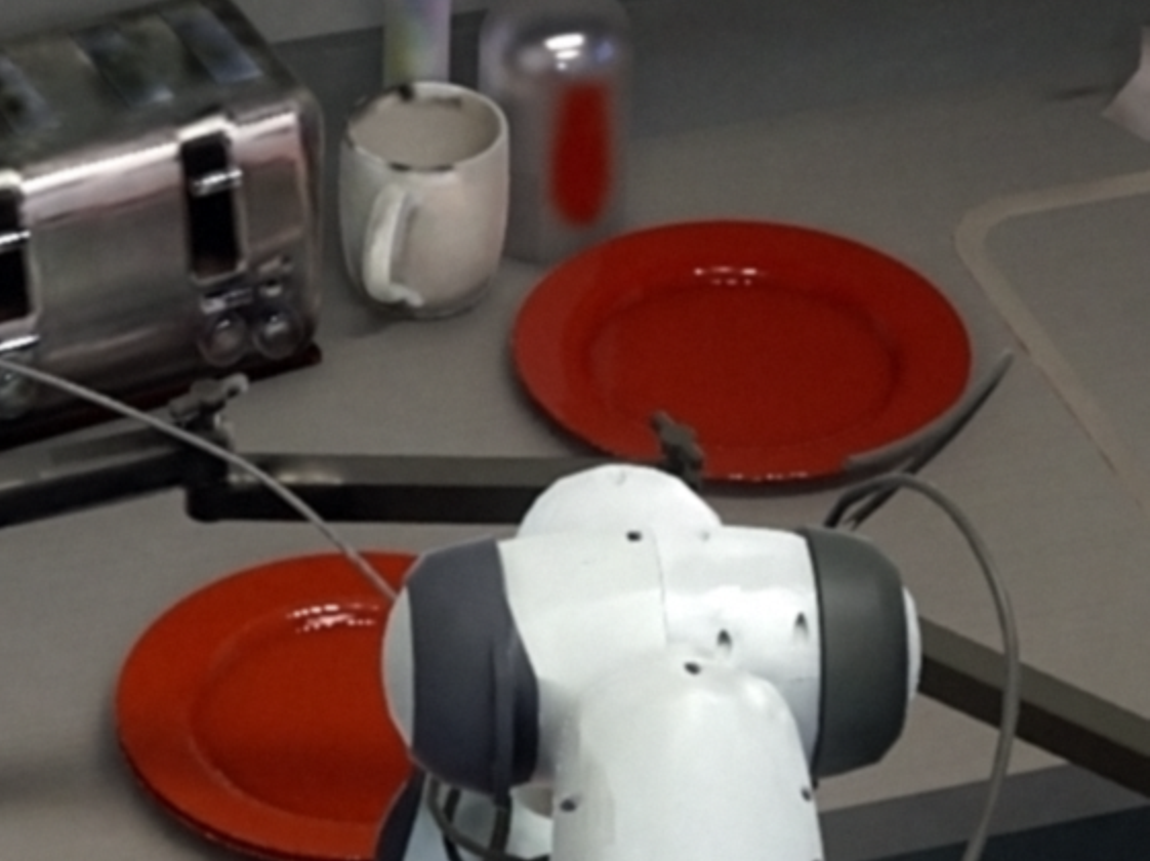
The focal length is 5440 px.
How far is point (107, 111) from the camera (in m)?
3.048
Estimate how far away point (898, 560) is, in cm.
300.2
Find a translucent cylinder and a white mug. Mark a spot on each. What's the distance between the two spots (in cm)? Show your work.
Translucent cylinder: at (411, 13), depth ≈ 316.5 cm
White mug: at (423, 265), depth ≈ 315.6 cm
Gap across the image ≈ 14.8 cm
Depth gap = 316.5 − 315.6 = 0.9 cm
Distance = √(gap across the image² + depth gap²) = √(14.8² + 0.9²) = 14.8 cm
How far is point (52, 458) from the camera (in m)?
2.613
